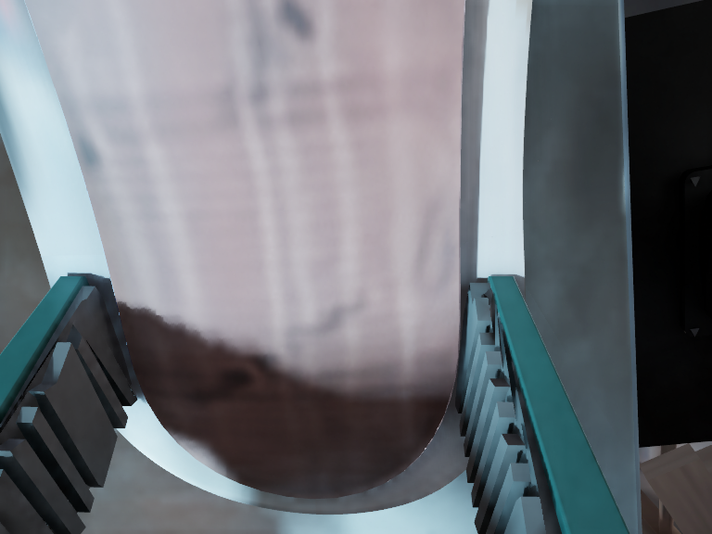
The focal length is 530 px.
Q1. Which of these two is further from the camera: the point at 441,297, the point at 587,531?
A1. point at 441,297

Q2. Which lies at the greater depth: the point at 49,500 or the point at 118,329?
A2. point at 118,329

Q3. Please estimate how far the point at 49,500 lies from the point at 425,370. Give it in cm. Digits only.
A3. 5.6

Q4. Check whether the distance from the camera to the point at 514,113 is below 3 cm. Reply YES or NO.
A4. NO.

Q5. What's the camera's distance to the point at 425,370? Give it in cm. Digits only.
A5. 8.7

